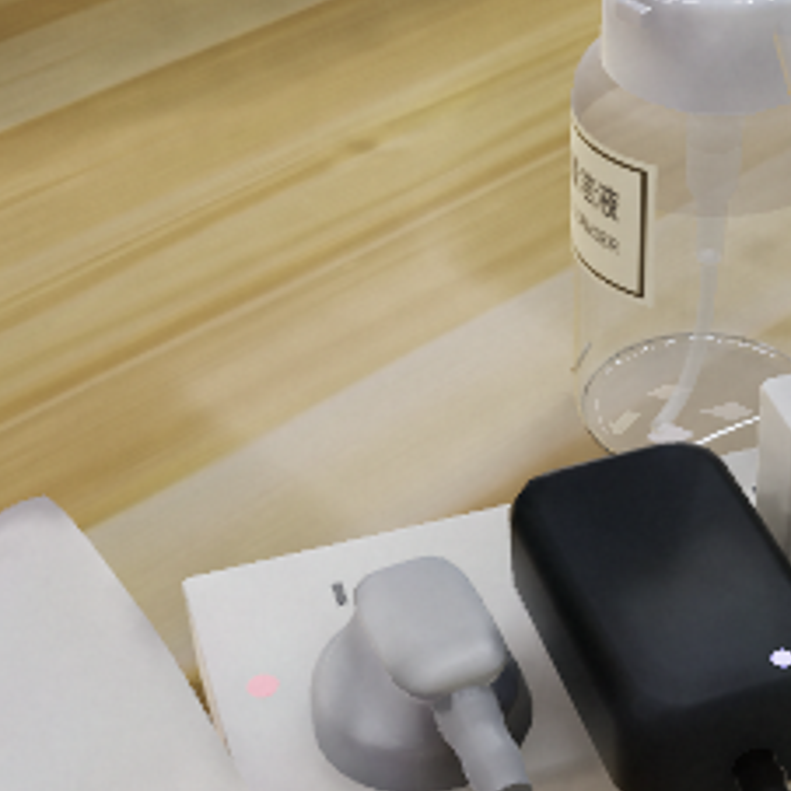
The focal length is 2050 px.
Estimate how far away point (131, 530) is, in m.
0.43
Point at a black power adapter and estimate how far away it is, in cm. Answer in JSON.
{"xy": [708, 705], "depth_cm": 31.2}
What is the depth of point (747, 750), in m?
0.32
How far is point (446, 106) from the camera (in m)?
0.57
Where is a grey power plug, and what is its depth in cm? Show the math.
Location: (446, 708)
Opposite edges: (308, 686), (528, 686)
Apparent span = 528 - 308 = 220 px
Actual span ≈ 3.7 cm
Depth = focal length × actual span / apparent span = 2050 × 3.7 / 220 = 34.5 cm
